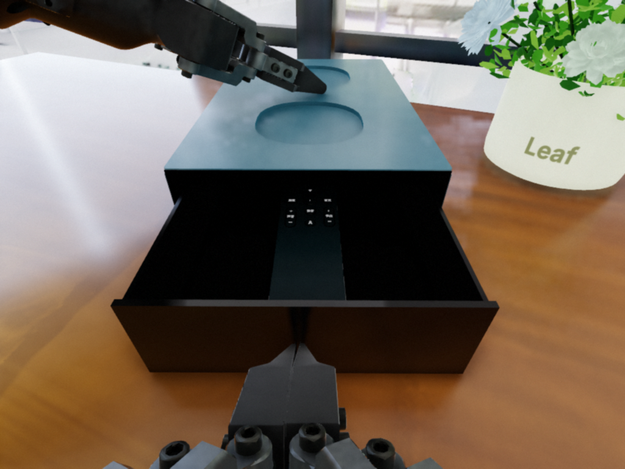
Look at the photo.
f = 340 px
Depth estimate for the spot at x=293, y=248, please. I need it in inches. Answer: Estimated at 7.4 in.
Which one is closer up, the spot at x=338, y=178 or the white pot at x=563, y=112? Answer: Pretty sure it's the spot at x=338, y=178.
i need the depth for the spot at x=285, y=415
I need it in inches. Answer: 3.0 in from the camera.
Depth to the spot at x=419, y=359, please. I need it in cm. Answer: Looks like 14.2 cm.
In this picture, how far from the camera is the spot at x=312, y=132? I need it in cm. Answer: The camera is 21.5 cm from the spot at x=312, y=132.
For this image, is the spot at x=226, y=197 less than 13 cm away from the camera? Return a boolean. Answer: false
